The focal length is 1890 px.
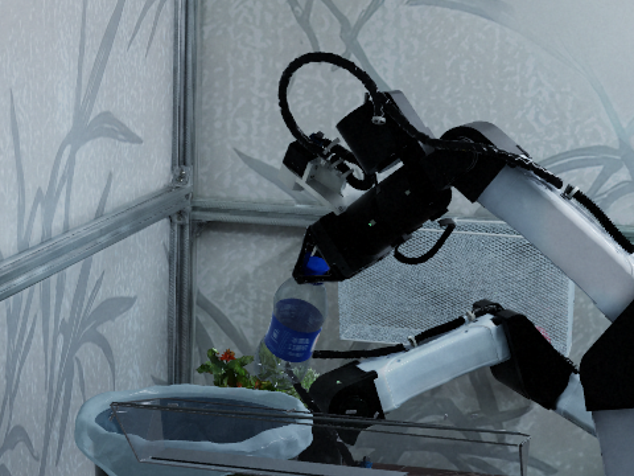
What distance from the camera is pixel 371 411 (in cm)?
221.8

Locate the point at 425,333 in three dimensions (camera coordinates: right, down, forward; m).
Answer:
(0.129, 0.114, 2.253)

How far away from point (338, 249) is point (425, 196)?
11.1cm

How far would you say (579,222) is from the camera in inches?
71.44

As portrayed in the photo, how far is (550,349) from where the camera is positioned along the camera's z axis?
2.280m

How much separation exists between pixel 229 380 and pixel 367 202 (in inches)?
29.46

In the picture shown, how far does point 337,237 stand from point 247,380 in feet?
2.329

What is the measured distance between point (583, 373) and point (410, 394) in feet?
1.518

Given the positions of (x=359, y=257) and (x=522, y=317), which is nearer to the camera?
(x=359, y=257)

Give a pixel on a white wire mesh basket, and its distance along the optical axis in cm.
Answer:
[374,329], 279.0 cm

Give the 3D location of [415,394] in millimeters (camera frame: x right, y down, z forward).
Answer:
(117, 186, 2248)

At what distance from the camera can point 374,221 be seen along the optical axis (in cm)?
189.4

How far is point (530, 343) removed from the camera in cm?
226.8

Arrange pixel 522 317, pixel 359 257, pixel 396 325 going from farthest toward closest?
pixel 396 325
pixel 522 317
pixel 359 257

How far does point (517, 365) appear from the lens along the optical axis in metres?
2.272

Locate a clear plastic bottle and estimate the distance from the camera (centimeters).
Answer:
(275, 364), 203.8 centimeters

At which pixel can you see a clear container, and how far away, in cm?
[245, 435], 157.9 cm

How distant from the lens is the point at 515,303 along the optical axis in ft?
9.040

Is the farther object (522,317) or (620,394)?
(522,317)

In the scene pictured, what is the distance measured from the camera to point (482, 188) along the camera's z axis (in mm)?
1829
